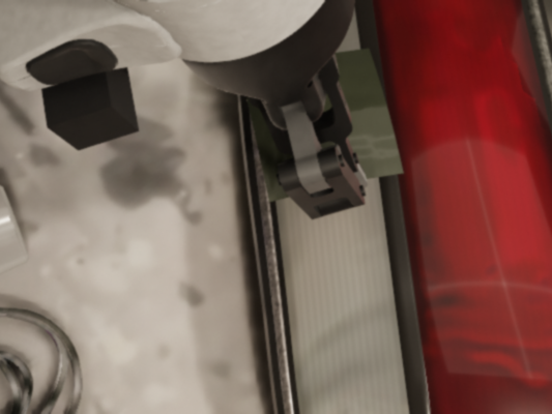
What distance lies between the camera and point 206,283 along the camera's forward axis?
24.76 inches

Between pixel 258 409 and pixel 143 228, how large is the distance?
0.441 feet

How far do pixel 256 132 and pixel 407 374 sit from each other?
0.145m

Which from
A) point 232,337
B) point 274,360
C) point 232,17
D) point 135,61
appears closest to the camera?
point 232,17

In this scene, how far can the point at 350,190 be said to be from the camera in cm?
42.3

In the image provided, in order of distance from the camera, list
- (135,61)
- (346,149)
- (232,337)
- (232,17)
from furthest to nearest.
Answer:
(232,337), (346,149), (135,61), (232,17)

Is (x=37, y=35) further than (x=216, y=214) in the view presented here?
No

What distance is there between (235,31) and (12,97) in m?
0.383

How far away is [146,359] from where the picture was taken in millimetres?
614

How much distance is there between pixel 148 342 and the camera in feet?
2.025

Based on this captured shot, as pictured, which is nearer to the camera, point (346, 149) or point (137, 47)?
point (137, 47)

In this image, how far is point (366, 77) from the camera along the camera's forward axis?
0.523 m

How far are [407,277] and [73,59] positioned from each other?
24.6cm

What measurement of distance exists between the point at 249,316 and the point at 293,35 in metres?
0.292

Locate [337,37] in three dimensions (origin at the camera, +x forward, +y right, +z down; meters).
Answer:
(0.384, 0.023, -0.063)

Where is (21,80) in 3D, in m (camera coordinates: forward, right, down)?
(0.355, -0.088, -0.044)

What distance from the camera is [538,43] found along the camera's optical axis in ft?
1.926

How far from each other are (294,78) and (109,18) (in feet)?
0.283

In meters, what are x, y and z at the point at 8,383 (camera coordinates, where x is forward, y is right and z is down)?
(0.611, -0.160, 0.105)

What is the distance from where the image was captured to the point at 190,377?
1.999ft

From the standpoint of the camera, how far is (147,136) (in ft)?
2.178

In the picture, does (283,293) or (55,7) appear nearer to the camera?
(55,7)

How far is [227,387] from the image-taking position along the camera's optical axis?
1.990ft
